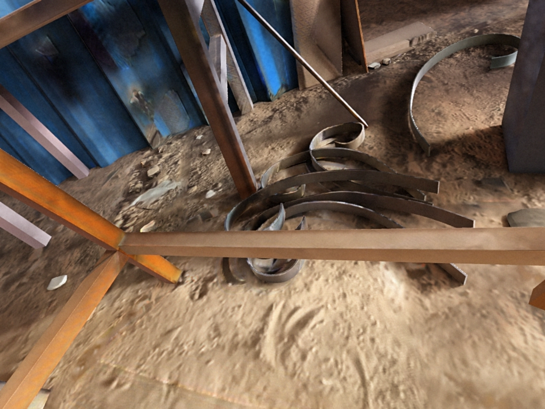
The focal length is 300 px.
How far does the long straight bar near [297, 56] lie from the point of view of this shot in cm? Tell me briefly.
Close to 56.6cm.

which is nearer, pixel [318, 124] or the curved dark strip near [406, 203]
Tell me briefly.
I'd say the curved dark strip near [406, 203].

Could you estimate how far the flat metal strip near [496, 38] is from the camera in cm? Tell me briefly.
It's 74.7cm away.

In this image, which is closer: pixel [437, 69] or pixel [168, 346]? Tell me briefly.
Pretty sure it's pixel [168, 346].

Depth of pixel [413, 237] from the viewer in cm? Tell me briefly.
About 28.2cm from the camera.

